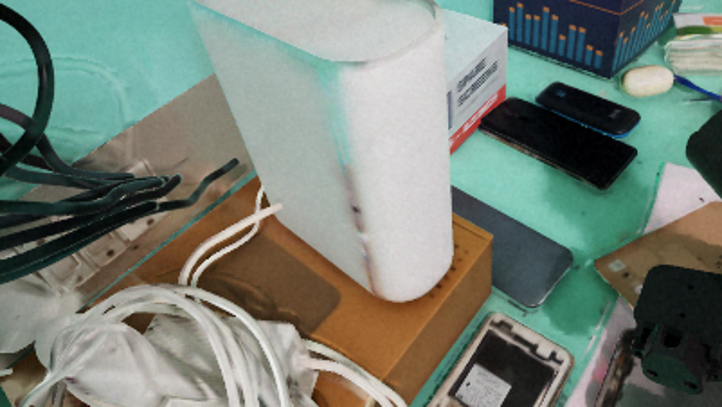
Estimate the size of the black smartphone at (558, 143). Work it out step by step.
True span ≈ 16.4 cm
Opposite edges: (488, 112), (622, 171)
Apparent span = √((622 − 488)² + (171 − 112)²) = 146 px
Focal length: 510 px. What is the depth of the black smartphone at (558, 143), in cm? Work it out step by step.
Distance = focal length × true span ÷ apparent span = 510 × 16.4 ÷ 146 = 57.3 cm
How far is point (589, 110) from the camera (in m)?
0.598
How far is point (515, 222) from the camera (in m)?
0.501
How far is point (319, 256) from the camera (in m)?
0.409
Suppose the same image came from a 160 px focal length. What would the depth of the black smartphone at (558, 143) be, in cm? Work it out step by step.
Distance = focal length × true span ÷ apparent span = 160 × 16.4 ÷ 146 = 18.0 cm
